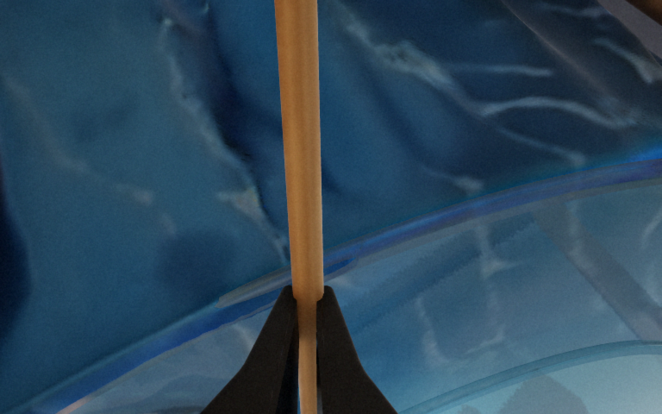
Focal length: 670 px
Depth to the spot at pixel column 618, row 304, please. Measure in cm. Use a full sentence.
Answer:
Relative to the camera, the spot at pixel column 618, row 304 sits at a depth of 60 centimetres.
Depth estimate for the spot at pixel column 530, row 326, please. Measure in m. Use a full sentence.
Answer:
Seen from the camera, the spot at pixel column 530, row 326 lies at a depth of 0.54 metres.
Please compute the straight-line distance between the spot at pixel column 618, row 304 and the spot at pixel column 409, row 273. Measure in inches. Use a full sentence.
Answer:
In the real scene, the spot at pixel column 618, row 304 and the spot at pixel column 409, row 273 are separated by 11 inches, point to point.
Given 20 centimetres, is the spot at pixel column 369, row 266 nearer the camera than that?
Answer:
no
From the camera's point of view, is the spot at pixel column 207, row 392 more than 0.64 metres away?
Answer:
no
